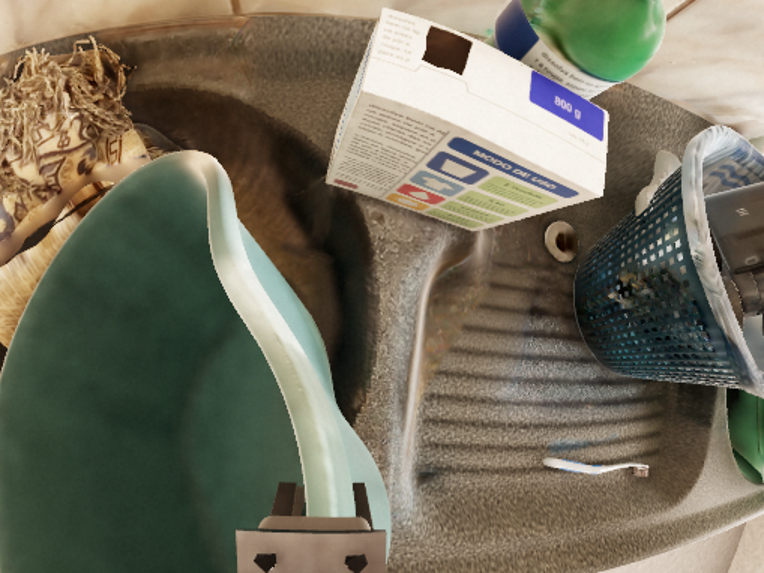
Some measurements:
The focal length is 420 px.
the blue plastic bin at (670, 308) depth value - 28 cm
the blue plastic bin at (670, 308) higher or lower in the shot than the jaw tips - higher
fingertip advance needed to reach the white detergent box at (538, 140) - 7 cm
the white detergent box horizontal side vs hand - right
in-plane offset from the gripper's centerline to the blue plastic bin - right: 29 cm, up: 6 cm
